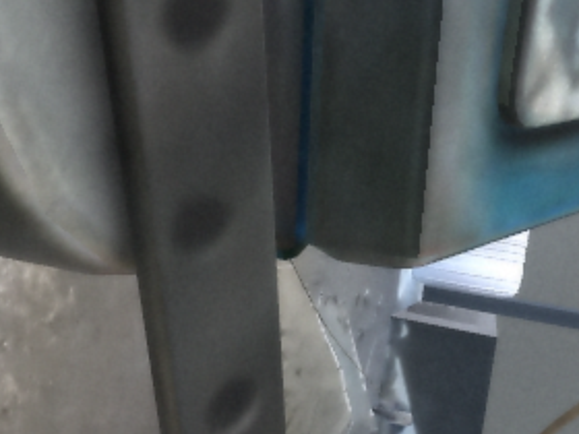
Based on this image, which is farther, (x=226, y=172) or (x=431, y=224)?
(x=431, y=224)

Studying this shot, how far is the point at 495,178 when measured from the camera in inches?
5.29

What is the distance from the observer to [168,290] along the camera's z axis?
10.0 cm

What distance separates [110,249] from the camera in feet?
0.327

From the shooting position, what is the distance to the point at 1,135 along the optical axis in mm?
77

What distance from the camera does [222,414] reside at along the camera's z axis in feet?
0.375

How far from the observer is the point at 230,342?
0.362 feet

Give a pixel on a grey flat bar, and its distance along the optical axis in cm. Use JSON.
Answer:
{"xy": [218, 170], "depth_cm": 9.8}

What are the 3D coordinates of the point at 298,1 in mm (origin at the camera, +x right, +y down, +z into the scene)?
(2, -39, 124)

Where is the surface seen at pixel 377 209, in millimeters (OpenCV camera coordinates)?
(15, -1, 125)

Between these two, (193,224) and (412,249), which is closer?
(193,224)

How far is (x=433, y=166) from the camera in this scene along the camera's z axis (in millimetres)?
122

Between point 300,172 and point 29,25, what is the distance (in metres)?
0.068

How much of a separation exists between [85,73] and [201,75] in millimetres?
15

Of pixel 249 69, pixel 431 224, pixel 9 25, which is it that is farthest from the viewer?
pixel 431 224

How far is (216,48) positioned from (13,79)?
0.028 m

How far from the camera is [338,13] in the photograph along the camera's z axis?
0.116 metres
